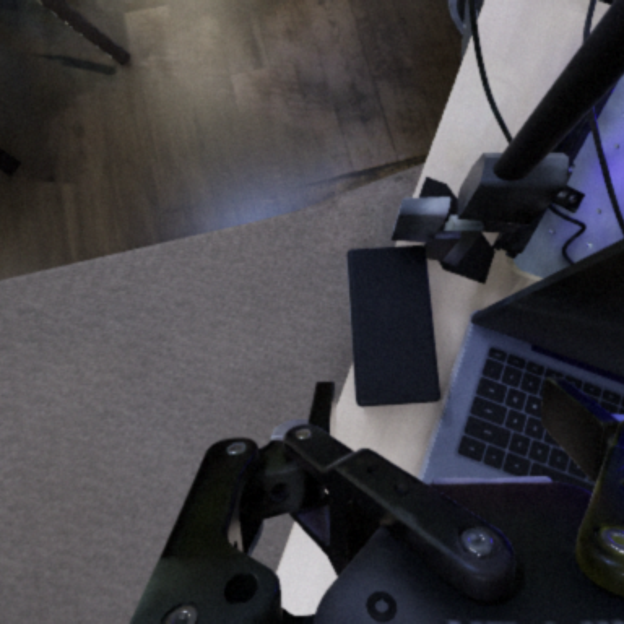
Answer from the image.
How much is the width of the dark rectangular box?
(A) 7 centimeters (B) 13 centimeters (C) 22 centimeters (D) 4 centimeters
A
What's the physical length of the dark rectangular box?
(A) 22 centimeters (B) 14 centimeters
B
